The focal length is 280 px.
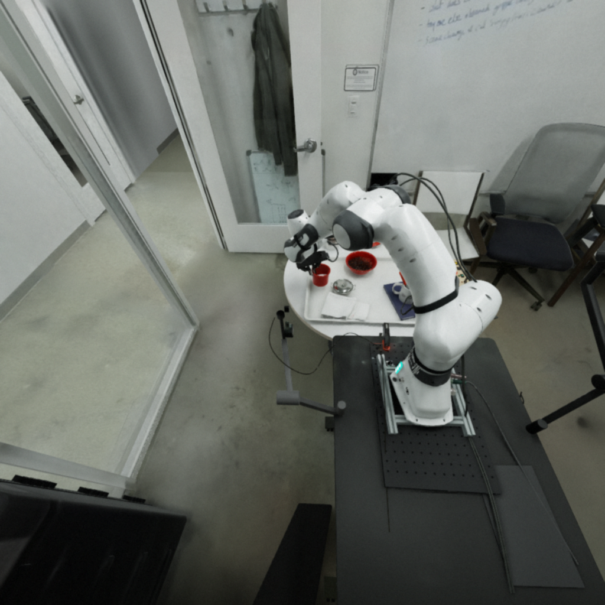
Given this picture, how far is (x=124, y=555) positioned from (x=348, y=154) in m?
2.512

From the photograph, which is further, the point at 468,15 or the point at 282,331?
the point at 468,15

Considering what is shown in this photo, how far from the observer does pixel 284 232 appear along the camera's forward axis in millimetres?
2541

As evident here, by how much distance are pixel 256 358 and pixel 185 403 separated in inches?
21.33

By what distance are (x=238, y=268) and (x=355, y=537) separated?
2266 mm

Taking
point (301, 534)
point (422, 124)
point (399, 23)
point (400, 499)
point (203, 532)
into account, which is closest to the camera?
point (400, 499)

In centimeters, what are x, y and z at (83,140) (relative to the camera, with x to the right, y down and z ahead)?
(-88.8, -65.4, 112.8)

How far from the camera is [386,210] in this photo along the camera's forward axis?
2.168 feet

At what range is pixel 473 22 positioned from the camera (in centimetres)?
149.8

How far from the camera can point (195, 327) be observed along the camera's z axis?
2158 mm

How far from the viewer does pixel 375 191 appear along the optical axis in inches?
27.89

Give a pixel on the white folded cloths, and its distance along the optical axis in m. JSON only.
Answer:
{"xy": [337, 308], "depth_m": 1.318}

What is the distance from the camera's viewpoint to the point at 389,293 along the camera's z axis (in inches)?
53.83

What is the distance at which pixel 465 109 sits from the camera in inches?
70.83

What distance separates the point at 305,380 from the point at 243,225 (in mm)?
1493

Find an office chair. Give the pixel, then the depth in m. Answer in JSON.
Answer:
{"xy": [559, 176], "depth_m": 1.859}

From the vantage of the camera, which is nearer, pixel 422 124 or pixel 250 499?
pixel 250 499

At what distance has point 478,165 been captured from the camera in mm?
2049

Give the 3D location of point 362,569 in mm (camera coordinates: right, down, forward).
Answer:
(144, 642, 670)
